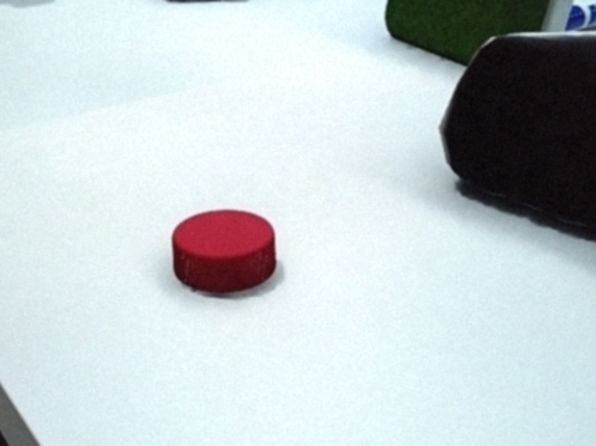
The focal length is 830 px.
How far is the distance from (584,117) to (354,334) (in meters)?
0.104

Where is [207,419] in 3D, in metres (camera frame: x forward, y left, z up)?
(0.193, 0.021, -0.046)

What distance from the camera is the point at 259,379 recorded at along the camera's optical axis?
0.678 feet

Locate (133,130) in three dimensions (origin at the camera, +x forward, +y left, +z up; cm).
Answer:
(35.9, 7.2, 4.0)

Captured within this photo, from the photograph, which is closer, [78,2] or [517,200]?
[517,200]

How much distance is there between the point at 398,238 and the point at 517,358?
69 mm

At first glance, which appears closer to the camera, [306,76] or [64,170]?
[64,170]

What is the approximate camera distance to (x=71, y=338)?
0.222 metres

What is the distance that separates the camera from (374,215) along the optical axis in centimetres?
28.6

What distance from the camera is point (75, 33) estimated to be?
0.505 meters

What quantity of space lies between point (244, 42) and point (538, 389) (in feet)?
1.076

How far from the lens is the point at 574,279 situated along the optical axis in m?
0.249

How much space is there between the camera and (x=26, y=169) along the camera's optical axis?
32.2 cm

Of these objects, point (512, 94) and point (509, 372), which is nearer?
point (509, 372)

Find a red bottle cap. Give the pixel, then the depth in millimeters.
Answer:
[220, 253], 236 millimeters

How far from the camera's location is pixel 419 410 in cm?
19.6

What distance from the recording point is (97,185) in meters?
0.309

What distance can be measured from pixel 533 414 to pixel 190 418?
0.080 metres
